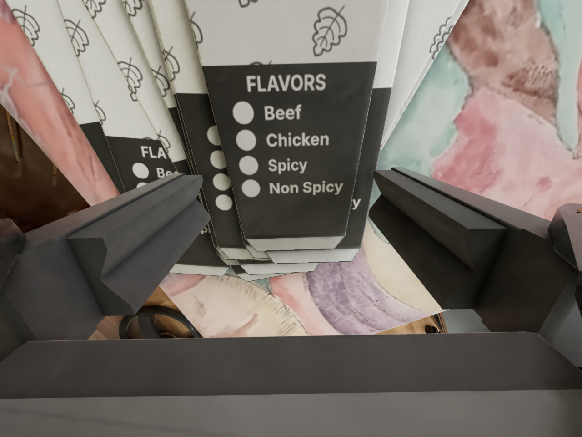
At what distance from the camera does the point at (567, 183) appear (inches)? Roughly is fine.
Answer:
approximately 6 inches
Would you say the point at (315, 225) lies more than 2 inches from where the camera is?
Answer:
yes
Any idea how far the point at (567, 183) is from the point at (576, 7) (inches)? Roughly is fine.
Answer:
approximately 4 inches
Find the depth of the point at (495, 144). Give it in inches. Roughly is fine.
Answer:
approximately 5 inches
